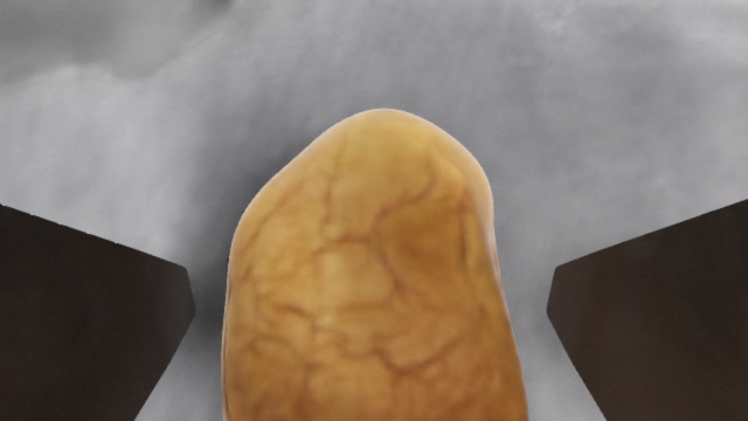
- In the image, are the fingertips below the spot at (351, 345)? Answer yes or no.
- No.
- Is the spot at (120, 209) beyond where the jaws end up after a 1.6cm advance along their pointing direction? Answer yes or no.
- Yes.
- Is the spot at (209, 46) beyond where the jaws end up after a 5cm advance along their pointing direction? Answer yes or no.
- Yes.
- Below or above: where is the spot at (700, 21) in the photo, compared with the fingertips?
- In the photo, the spot at (700, 21) is above the fingertips.
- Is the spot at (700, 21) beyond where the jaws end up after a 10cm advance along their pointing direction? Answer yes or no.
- No.
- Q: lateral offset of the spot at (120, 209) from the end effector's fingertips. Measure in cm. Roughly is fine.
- It's 7cm to the left.
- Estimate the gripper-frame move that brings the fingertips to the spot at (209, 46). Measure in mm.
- It's 52mm to the left, 37mm up and 77mm forward.
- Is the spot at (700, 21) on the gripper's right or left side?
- Pretty sure it's right.
